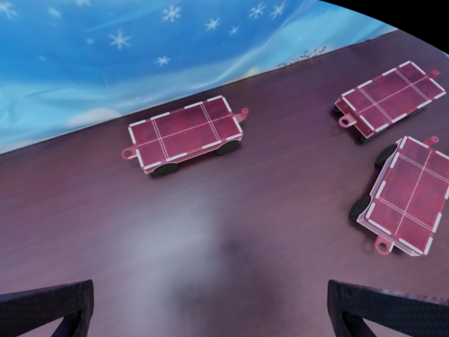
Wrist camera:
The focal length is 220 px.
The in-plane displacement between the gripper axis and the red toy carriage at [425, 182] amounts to 29.1 cm to the right and 3.4 cm up.
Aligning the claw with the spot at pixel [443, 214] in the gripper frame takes 34.9 cm to the right and 1.4 cm down.
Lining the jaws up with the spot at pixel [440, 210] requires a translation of 29.7 cm to the right and 0.1 cm up.
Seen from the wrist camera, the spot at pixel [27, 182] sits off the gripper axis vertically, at 3.2 cm up.
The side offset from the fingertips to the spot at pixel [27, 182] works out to 26.4 cm to the left.
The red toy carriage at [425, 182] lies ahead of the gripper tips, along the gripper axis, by 19.8 cm.
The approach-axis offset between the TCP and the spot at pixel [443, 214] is 22.7 cm.
